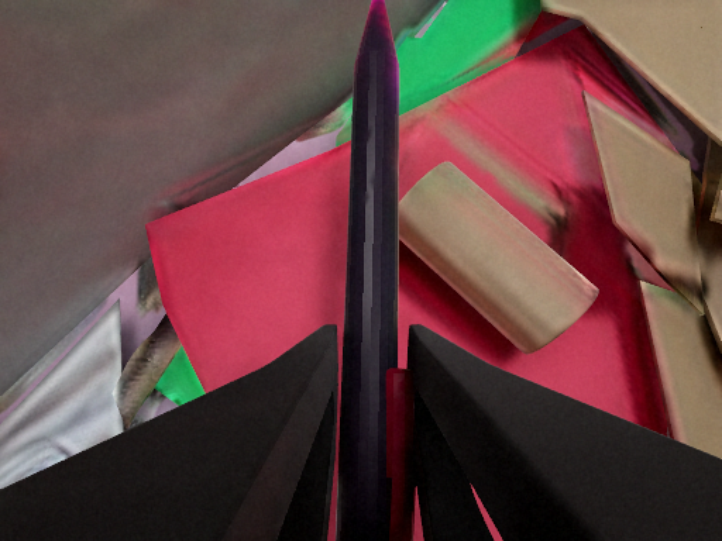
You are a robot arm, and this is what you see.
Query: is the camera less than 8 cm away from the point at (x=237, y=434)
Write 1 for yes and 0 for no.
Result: 1
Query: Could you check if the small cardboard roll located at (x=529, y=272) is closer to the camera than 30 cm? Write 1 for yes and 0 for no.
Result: 1
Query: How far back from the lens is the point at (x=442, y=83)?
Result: 22 cm.
